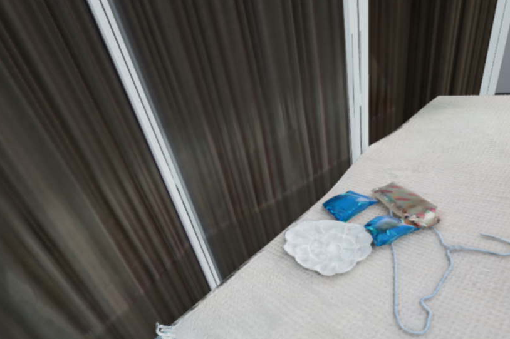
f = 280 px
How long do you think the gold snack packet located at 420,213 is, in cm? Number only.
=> 15.2
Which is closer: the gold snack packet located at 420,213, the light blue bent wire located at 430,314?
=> light blue bent wire
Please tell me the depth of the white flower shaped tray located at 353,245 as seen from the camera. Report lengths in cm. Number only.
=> 58.4
